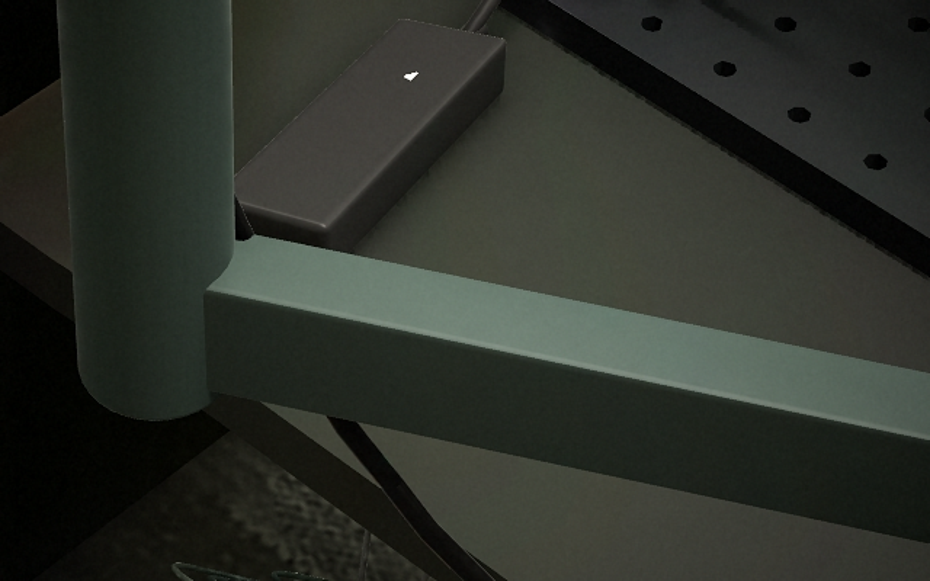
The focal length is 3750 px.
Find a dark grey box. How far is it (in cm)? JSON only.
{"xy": [427, 87], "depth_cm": 97.3}
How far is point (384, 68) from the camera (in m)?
0.978
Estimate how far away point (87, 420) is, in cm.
180.2
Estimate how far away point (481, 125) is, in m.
0.993
